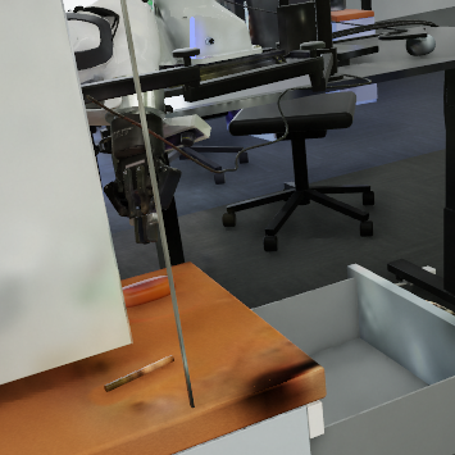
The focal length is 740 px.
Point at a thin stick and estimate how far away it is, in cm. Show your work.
Position in the image: (124, 378)
Endpoints: (104, 389), (173, 357)
Apparent span = √((173 - 104)² + (389 - 357)²) = 76 px
Real span ≈ 8.6 cm
Depth = focal length × real span / apparent span = 740 × 8.6 / 76 = 83.7 cm
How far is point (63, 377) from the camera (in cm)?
82.0
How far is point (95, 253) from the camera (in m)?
0.725
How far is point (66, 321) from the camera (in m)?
0.735
